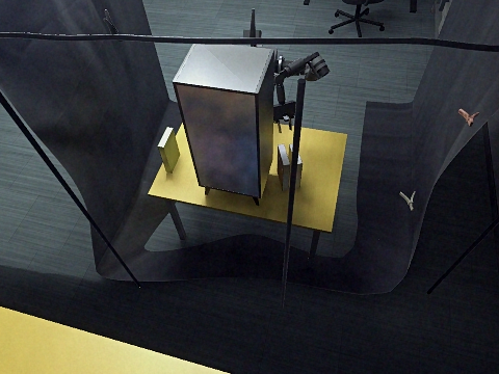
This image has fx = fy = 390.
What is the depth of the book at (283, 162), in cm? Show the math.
Real size ≈ 29.9 cm
Endpoints: (283, 144), (283, 190)
Apparent size = 190 − 144 = 46 px
Depth = focal length × real size ÷ apparent size = 390 × 29.9 ÷ 46 = 253.5 cm
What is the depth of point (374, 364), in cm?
256.4
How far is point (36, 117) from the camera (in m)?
1.943
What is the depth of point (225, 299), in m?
2.894
